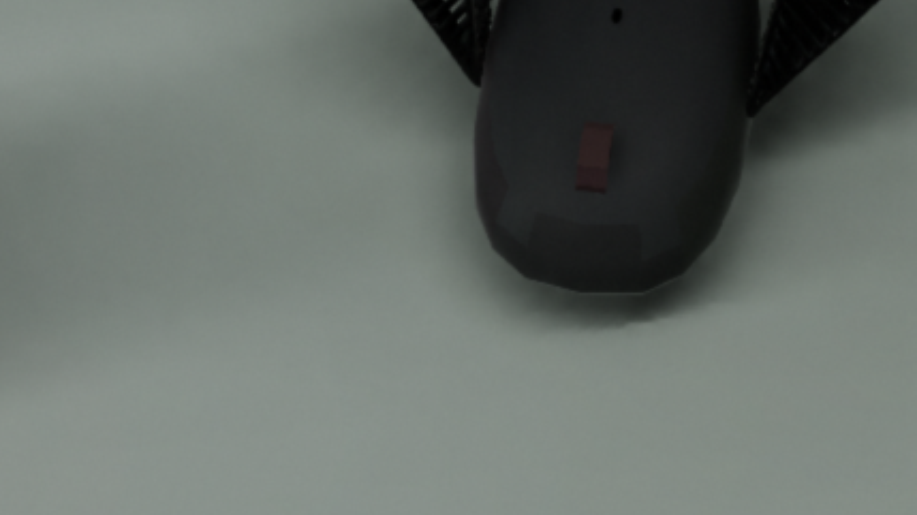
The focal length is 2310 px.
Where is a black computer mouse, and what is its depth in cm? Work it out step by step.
Pixel: (650, 163)
Edges: (483, 64), (745, 102)
Size in pixels = √((745 − 483)² + (102 − 64)²) = 265 px
Real size ≈ 5.8 cm
Depth = focal length × real size ÷ size in pixels = 2310 × 5.8 ÷ 265 = 50.6 cm
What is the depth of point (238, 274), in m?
0.536
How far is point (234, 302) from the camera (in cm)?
53.1
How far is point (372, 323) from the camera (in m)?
0.522
